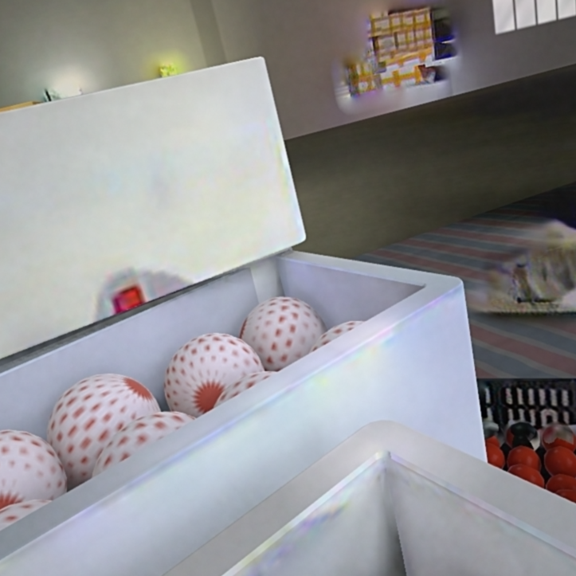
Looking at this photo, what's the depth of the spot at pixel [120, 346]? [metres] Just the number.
0.410
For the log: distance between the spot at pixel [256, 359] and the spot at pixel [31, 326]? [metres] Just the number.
0.163
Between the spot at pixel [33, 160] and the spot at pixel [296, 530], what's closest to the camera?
spot at pixel [296, 530]
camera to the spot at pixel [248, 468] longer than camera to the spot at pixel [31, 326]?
no
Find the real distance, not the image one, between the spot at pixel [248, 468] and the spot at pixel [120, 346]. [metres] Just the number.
0.199
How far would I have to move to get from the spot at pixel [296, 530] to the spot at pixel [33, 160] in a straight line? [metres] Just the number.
0.298
